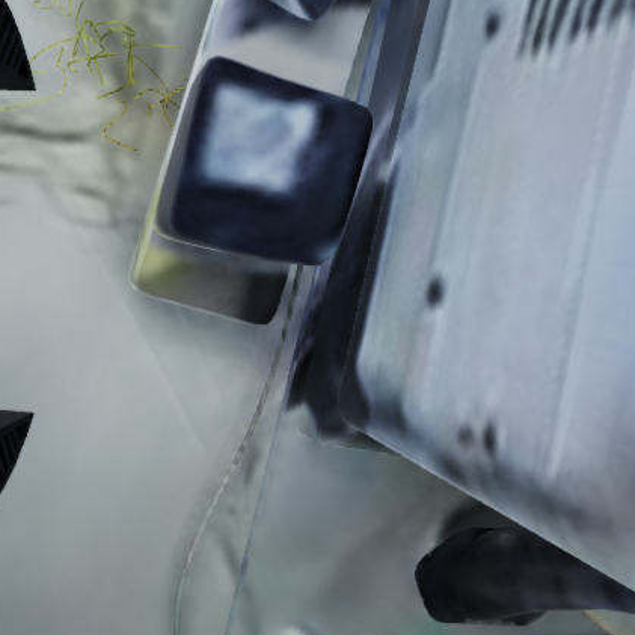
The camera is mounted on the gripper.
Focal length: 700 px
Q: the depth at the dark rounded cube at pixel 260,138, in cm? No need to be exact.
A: approx. 22 cm
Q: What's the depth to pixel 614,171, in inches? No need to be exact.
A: approx. 7 in
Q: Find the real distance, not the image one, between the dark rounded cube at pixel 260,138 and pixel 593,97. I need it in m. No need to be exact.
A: approx. 0.10 m
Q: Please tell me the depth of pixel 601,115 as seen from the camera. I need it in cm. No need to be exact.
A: approx. 18 cm
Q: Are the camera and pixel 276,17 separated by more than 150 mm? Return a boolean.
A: true
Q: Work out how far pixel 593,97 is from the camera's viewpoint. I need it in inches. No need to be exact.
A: approx. 7 in
